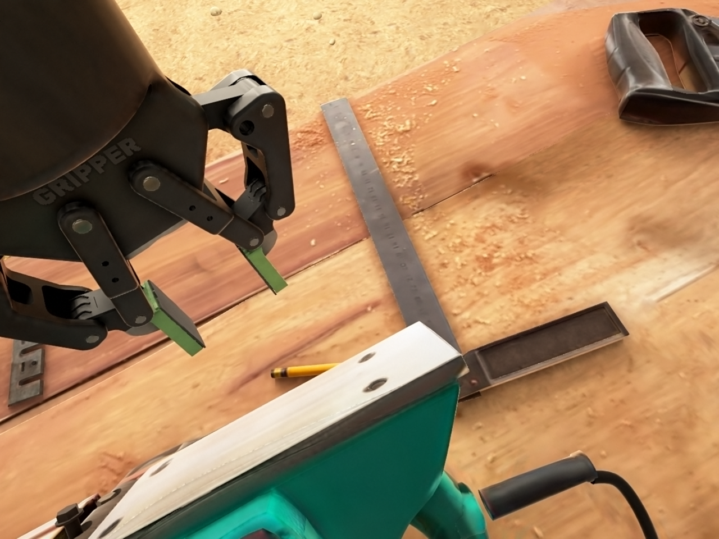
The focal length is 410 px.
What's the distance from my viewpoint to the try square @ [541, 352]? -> About 27.5 centimeters
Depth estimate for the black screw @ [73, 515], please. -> About 18.5 centimeters
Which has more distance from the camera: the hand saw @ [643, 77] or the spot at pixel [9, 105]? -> The hand saw @ [643, 77]
